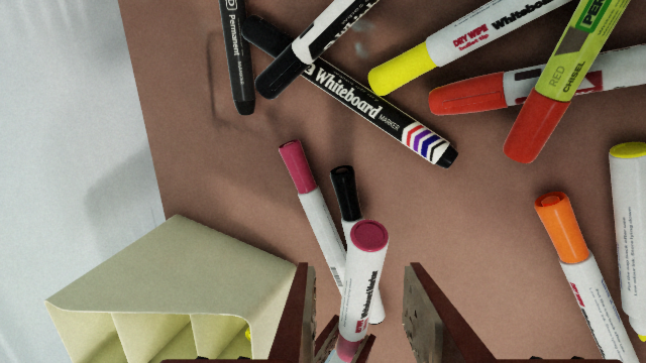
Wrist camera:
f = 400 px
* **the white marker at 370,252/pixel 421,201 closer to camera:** The white marker at 370,252
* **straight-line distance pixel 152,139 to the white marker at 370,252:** 0.28 meters
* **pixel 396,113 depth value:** 0.23 meters
